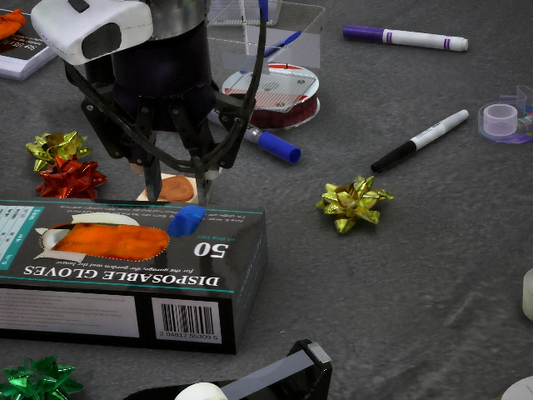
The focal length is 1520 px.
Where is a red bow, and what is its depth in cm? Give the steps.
Location: (83, 185)
Edges: (39, 175), (107, 177)
Span in pixels = √((107 − 39)² + (177 − 175)²) = 68 px
True span ≈ 6.4 cm
Distance from the camera = focal length × true span ÷ span in pixels = 1520 × 6.4 ÷ 68 = 143.1 cm
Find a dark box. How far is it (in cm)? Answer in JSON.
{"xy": [55, 287], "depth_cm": 121.0}
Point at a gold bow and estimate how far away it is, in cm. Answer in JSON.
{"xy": [361, 199], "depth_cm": 134.6}
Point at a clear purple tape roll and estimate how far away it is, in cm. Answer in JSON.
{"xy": [510, 118], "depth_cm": 145.9}
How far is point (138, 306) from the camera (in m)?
1.202
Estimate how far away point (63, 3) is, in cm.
110.4
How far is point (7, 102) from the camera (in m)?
1.616
